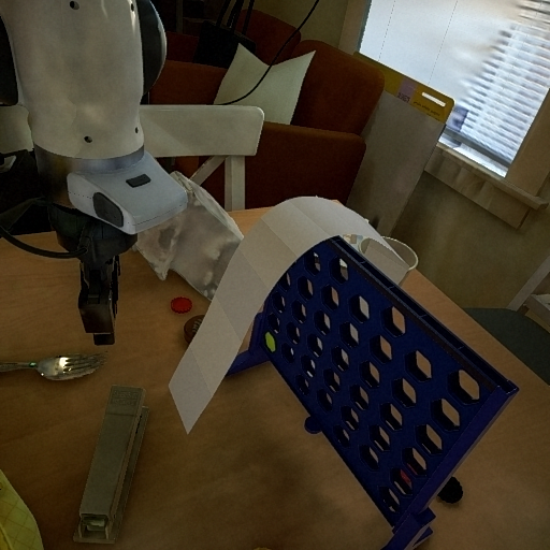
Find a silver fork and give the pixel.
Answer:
(46,366)

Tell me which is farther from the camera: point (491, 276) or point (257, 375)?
point (491, 276)

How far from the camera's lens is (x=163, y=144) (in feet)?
2.81

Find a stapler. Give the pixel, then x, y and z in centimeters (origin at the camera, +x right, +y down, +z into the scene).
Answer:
[110,450], at (-15.3, 16.3, 40.9)

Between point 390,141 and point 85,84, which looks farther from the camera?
point 390,141

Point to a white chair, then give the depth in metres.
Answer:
(203, 133), 0.880 metres

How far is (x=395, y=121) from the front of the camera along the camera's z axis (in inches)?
65.19

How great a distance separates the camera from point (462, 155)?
1.52 m

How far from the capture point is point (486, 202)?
1.46 m

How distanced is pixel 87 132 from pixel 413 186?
1429mm

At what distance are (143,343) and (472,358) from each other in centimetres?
41.7

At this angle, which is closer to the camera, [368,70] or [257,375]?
[257,375]

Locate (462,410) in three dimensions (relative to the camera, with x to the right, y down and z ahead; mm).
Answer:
(130, 94, 304)

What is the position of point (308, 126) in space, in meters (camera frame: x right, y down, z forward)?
(0.147, -0.644, 1.902)

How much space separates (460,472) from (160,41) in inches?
21.98

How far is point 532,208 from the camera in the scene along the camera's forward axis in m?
1.35

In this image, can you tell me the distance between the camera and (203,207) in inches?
24.68

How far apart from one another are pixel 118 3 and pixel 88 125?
0.08m

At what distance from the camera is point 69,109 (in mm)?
315

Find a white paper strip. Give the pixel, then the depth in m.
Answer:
(233, 305), 0.433 m

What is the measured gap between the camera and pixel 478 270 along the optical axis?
1555mm
